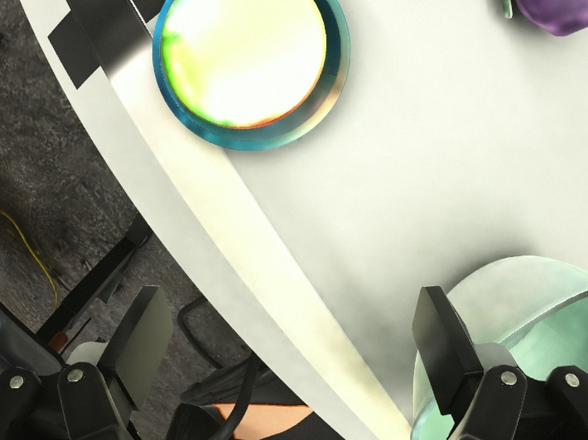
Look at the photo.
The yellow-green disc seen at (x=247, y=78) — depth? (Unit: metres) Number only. 0.123
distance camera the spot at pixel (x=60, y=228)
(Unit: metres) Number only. 1.092
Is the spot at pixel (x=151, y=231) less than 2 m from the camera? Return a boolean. true
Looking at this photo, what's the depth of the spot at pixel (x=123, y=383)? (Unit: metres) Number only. 0.070
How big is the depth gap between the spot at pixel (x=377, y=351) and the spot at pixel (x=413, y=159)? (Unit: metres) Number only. 0.054
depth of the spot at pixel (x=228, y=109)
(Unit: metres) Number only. 0.128
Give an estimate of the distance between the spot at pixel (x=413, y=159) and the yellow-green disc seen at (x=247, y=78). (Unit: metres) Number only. 0.097
